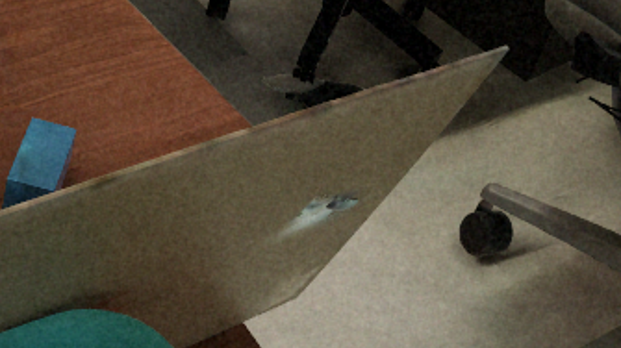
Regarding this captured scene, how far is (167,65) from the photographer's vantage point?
0.965m

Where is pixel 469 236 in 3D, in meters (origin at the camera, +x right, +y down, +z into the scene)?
(0.231, 0.090, 2.041)

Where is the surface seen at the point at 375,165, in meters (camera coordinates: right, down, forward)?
(0.039, -0.005, 0.836)

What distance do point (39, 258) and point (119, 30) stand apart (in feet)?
1.158

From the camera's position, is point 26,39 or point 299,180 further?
point 26,39

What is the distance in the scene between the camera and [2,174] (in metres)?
0.840

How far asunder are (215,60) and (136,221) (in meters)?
1.577

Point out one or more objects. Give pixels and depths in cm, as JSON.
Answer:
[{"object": "panel", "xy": [167, 254], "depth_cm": 75.8}]

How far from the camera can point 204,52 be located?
225.8 centimetres

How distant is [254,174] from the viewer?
731mm

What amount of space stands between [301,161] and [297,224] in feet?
0.331

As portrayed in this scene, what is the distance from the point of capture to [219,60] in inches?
88.72

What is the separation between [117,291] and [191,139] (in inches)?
6.93

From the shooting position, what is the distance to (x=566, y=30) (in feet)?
5.287

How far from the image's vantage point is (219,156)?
2.236 ft

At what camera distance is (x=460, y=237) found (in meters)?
2.064
